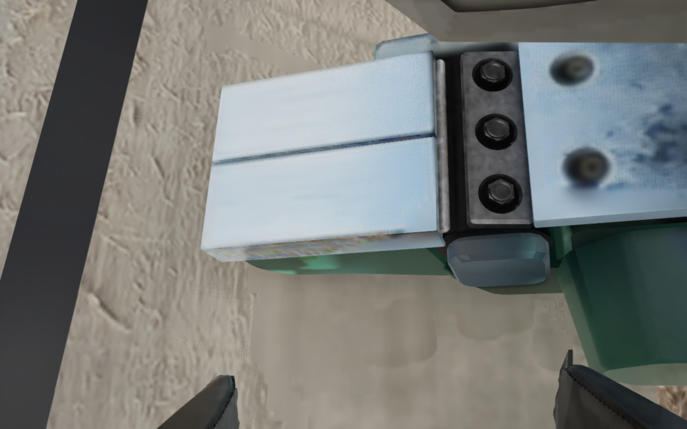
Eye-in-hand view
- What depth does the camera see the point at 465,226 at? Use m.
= 0.205
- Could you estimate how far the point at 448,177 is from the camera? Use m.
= 0.215
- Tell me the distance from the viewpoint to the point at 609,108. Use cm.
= 19.9
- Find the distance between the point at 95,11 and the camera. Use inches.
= 9.8
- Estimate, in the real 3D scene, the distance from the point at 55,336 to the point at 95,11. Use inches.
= 5.3
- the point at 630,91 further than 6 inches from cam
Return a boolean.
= true
